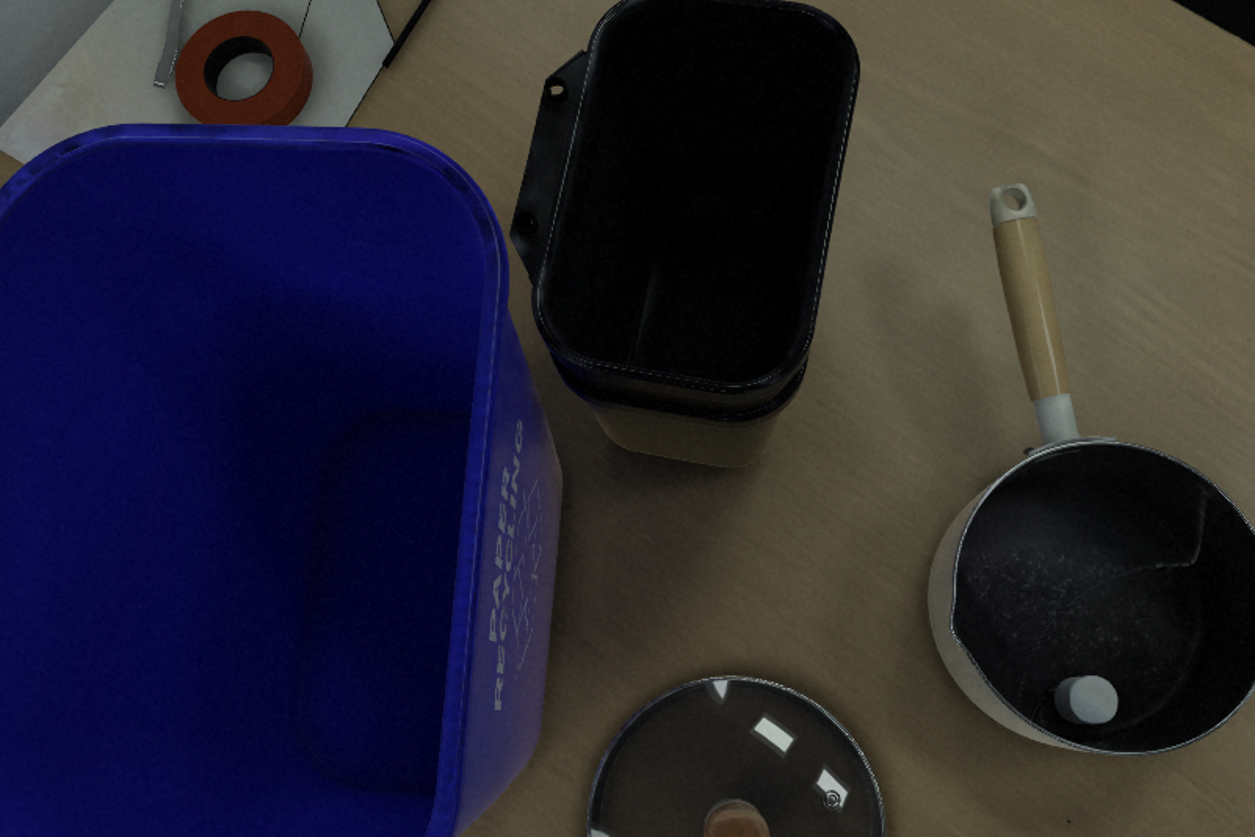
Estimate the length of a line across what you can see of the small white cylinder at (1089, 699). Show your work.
Physical span ≈ 3.4 cm
Opposite edges: (1054, 699), (1116, 699)
Span in pixels = 1116 - 1054 = 62 px
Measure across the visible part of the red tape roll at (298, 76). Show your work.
Physical span ≈ 9.4 cm
Opposite edges: (175, 68), (311, 68)
Span in pixels = 311 - 175 = 136 px
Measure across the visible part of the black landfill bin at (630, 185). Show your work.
Physical span ≈ 14.1 cm
Opposite edges: (526, 165), (833, 220)
Span in pixels = √((833 - 526)² + (220 - 165)²) = 312 px
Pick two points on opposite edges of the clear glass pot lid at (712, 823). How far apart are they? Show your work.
Physical span ≈ 17.0 cm
Opposite edges: (586, 823), (884, 823)
Span in pixels = 884 - 586 = 298 px
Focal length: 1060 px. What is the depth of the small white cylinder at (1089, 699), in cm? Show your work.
Distance from the camera = focal length × physical span / span in pixels = 1060 × 3.4 / 62 = 58.1 cm
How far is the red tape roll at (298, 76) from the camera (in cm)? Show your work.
Distance from the camera = focal length × physical span / span in pixels = 1060 × 9.4 / 136 = 73.3 cm
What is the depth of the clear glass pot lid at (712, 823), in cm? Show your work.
Distance from the camera = focal length × physical span / span in pixels = 1060 × 17.0 / 298 = 60.5 cm
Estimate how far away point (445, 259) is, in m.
0.463
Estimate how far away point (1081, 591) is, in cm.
62.3
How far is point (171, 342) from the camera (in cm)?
50.2
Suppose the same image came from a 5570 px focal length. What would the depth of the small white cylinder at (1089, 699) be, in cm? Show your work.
Distance from the camera = focal length × physical span / span in pixels = 5570 × 3.4 / 62 = 305.5 cm
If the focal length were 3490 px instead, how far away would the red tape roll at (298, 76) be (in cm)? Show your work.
Distance from the camera = focal length × physical span / span in pixels = 3490 × 9.4 / 136 = 241.2 cm
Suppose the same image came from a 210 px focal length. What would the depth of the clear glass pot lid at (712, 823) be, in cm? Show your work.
Distance from the camera = focal length × physical span / span in pixels = 210 × 17.0 / 298 = 12.0 cm
